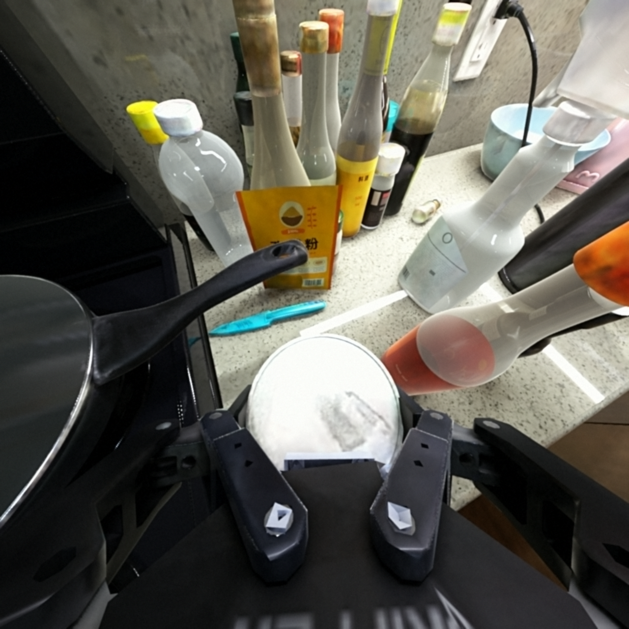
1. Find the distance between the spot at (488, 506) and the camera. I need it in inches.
about 33.7 inches
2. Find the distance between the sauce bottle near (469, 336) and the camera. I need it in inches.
about 5.2 inches
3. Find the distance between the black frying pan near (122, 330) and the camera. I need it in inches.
about 6.8 inches
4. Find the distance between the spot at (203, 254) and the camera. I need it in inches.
about 14.8 inches
